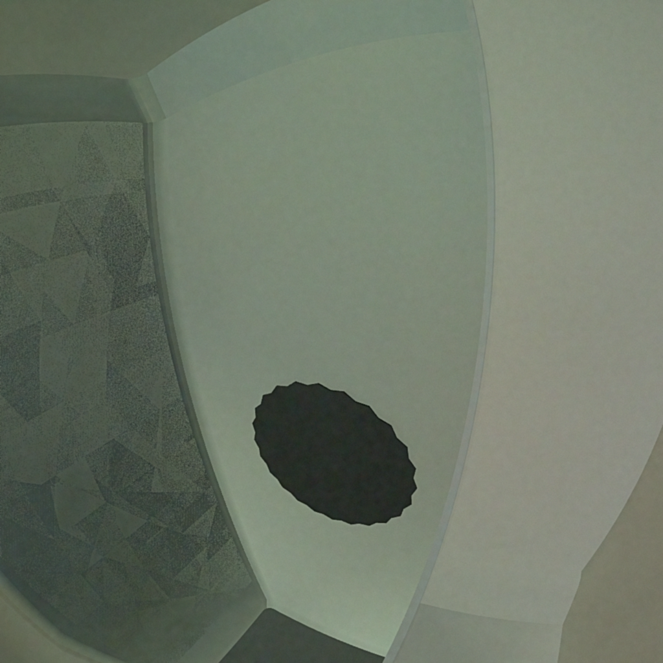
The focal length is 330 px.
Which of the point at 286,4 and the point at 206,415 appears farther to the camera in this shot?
the point at 206,415

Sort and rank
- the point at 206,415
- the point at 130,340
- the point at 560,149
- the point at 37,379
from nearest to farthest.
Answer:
the point at 560,149 → the point at 37,379 → the point at 130,340 → the point at 206,415

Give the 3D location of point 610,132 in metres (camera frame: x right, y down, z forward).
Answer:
(0.041, -0.029, 0.030)

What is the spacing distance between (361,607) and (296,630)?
72mm

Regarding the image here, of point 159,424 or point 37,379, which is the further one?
point 159,424

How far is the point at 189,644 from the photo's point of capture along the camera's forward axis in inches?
3.79

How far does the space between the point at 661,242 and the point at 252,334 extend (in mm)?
86

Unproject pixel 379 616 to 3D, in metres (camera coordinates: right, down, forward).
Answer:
(0.021, 0.124, 0.106)

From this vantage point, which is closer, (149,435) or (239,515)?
(149,435)

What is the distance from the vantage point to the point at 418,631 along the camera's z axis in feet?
0.199

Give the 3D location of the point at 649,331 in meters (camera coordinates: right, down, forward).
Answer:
(0.051, 0.000, 0.036)

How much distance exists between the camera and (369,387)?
0.069 m

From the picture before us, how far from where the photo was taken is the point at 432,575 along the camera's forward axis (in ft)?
0.233

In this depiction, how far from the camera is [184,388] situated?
0.326 ft

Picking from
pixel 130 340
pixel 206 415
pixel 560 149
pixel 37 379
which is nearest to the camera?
pixel 560 149

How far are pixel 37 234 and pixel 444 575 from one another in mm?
134

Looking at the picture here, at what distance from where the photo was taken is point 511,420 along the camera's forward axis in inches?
2.09

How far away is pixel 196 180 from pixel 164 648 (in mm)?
181

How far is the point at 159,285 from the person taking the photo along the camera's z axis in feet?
0.285

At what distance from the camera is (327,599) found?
4.67 inches

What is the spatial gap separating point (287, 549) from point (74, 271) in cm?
12.4

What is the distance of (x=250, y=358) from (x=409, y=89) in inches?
2.77

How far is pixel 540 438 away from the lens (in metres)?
0.051
